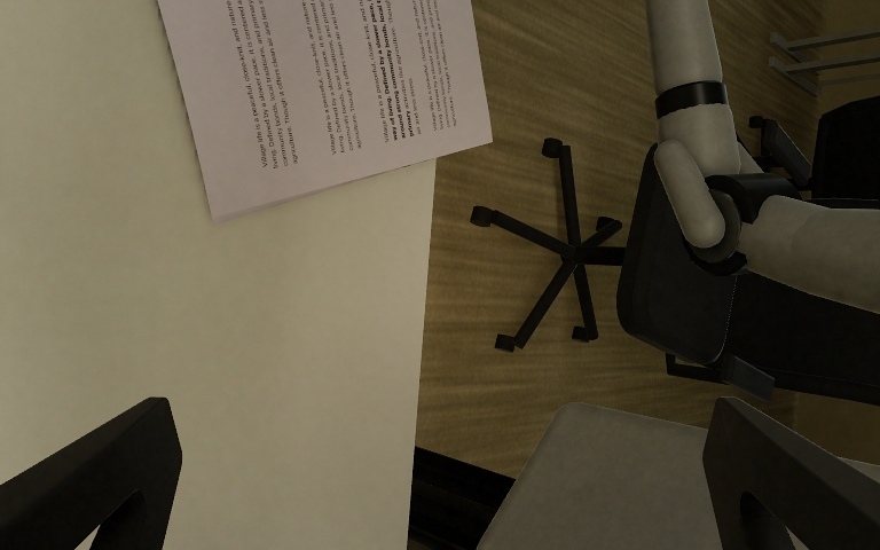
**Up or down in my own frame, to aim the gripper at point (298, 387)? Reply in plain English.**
In gripper coordinates, the vertical direction toward point (298, 387) is down.

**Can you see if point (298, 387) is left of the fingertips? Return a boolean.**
True

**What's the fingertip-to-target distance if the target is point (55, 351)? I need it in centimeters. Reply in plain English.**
Distance from the claw tips to point (55, 351) is estimated at 39 centimeters.

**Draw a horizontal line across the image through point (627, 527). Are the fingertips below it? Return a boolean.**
False.

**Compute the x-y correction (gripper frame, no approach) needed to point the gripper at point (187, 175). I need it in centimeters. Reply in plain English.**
Aligning the claw with point (187, 175) in the gripper's own frame takes 17 centimeters left and 11 centimeters down.

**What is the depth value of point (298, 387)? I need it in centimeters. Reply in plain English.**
From the lens, point (298, 387) is about 55 centimeters away.

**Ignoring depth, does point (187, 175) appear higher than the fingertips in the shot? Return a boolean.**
True.

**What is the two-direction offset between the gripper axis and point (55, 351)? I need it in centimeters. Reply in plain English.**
The in-plane displacement from the gripper axis to point (55, 351) amounts to 23 centimeters left and 18 centimeters down.

